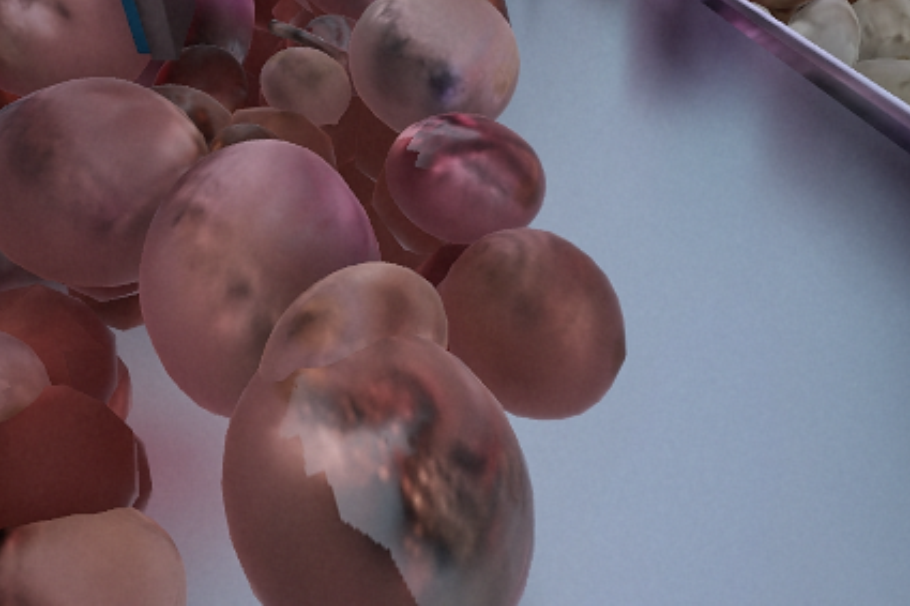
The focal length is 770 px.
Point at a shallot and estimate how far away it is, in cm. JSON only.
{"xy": [114, 138], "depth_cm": 13.7}
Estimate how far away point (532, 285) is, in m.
0.11
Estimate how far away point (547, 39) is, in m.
0.20
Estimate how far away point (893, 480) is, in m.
0.08
